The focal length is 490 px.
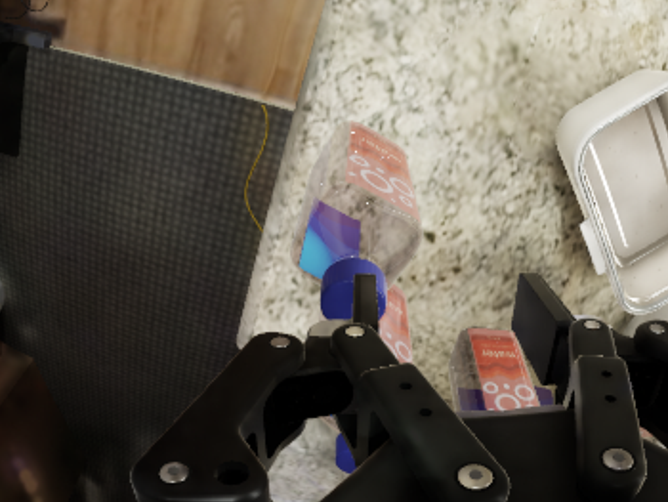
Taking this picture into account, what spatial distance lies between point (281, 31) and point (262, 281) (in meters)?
0.915

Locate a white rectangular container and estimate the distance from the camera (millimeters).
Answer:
[634, 170], 350 millimeters

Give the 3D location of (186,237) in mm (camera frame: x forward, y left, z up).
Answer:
(1474, 455, 35)

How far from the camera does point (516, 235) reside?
0.394m

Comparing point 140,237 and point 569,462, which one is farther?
point 140,237

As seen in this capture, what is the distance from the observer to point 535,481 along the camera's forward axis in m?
0.076

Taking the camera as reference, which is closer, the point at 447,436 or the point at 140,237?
the point at 447,436

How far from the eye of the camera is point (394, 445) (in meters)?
0.089

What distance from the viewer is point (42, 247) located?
1.543 meters

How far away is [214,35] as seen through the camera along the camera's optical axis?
1.153 meters

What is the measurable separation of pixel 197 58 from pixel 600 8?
1.103 metres

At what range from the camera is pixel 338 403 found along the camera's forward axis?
0.401 feet

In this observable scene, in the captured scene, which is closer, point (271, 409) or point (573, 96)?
point (271, 409)

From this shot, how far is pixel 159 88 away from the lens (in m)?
1.232

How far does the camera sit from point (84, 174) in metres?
1.383

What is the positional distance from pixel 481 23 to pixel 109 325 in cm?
173.8

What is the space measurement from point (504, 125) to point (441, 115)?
5.0 cm

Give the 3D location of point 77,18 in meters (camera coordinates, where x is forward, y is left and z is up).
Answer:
(1.132, 0.721, 0.628)
